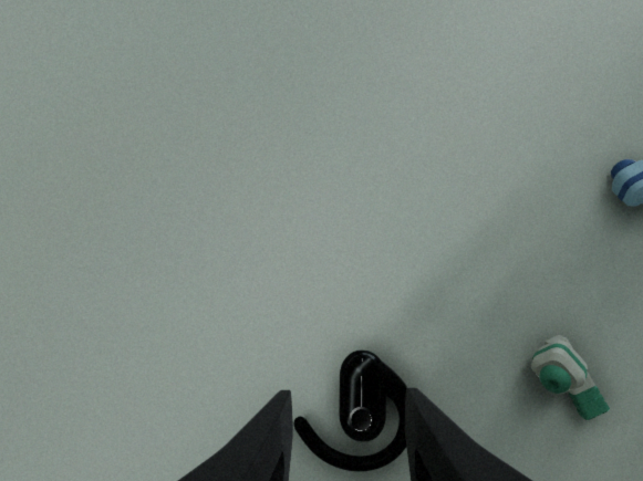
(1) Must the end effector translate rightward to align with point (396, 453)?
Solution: Yes
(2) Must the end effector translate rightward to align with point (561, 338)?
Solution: Yes
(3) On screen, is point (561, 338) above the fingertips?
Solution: Yes
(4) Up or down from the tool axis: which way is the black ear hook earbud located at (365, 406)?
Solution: down
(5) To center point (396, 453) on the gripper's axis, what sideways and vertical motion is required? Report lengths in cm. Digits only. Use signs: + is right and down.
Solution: (1.7, 3.7)
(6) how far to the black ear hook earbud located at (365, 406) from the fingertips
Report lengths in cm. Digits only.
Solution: 3.3
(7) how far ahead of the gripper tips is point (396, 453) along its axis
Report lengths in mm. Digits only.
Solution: 20
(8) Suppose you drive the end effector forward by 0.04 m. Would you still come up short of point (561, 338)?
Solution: No
